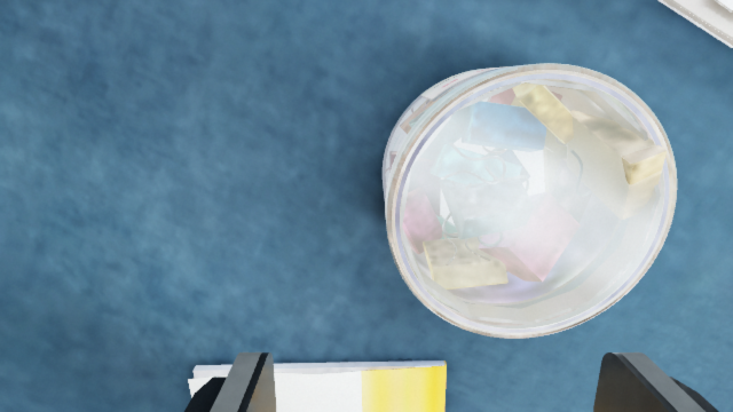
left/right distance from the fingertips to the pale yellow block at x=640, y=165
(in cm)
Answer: right by 7.3
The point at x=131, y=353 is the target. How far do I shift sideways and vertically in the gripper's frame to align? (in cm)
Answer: left by 15.4 / down by 8.2
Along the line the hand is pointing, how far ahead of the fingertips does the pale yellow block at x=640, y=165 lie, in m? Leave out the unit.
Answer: 0.049
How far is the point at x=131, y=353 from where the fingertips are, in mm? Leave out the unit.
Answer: 215
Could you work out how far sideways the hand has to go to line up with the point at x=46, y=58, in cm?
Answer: left by 16.6
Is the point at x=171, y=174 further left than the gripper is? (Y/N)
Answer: Y
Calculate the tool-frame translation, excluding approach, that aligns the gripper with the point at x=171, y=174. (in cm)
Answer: left by 11.6 / up by 2.5
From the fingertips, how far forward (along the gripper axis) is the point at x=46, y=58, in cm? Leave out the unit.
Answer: 12.0
